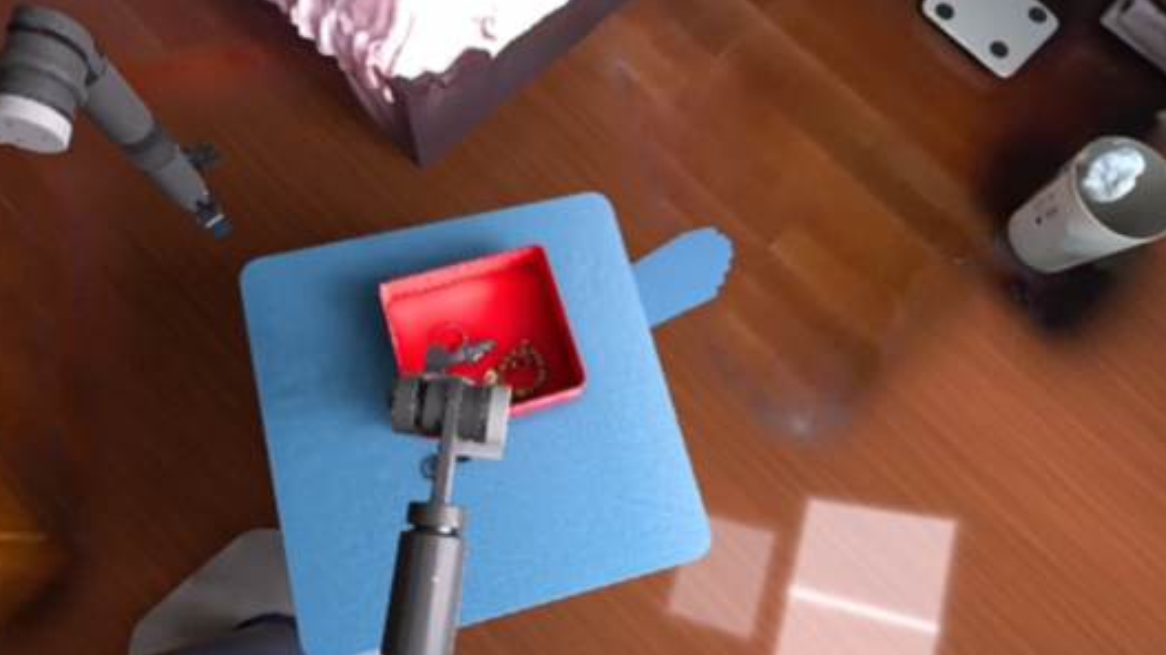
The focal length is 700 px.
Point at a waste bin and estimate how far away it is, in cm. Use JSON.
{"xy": [1096, 182], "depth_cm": 153.1}
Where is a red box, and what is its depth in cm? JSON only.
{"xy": [521, 286], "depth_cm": 110.5}
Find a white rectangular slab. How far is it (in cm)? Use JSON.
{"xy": [996, 9], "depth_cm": 195.9}
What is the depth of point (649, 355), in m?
1.10
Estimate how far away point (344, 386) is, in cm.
104.4
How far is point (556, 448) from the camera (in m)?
1.05
